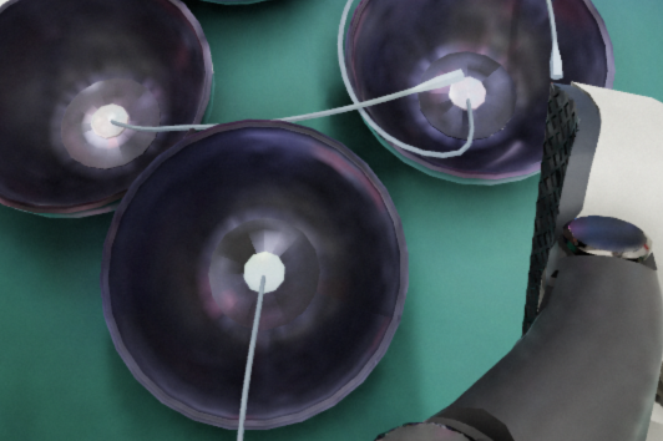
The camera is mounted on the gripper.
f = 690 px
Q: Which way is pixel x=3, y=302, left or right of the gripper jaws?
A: Left
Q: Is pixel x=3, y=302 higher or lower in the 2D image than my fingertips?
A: Lower
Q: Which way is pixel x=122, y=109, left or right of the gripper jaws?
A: Left
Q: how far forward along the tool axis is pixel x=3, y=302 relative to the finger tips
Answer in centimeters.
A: Around 6.0 cm
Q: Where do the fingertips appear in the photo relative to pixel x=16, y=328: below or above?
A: Above
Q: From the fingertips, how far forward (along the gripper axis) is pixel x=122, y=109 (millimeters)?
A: Around 99 mm
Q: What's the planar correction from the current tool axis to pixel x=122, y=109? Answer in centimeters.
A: 6.0 cm to the left, then 2.2 cm down
